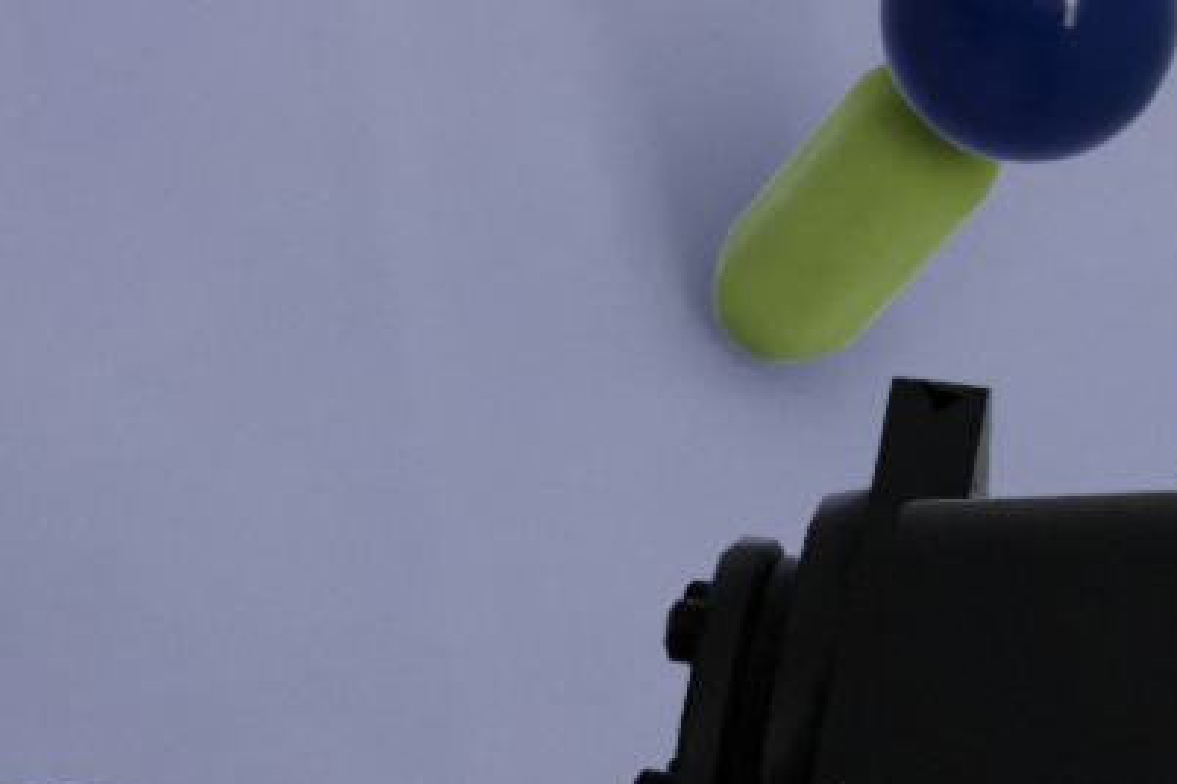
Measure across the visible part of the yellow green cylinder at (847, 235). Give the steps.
Physical size ≈ 2.1 cm
Opposite edges: (776, 173), (903, 284)
Size in the image = √((903 - 776)² + (284 - 173)²) = 169 px
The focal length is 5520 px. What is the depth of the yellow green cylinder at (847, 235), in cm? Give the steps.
Depth = focal length · physical size / size in the image = 5520 · 2.1 / 169 = 68.6 cm
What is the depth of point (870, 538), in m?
0.33
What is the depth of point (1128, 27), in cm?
62.3
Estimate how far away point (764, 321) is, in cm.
67.4
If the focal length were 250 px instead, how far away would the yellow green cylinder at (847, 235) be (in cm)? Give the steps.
Depth = focal length · physical size / size in the image = 250 · 2.1 / 169 = 3.1 cm
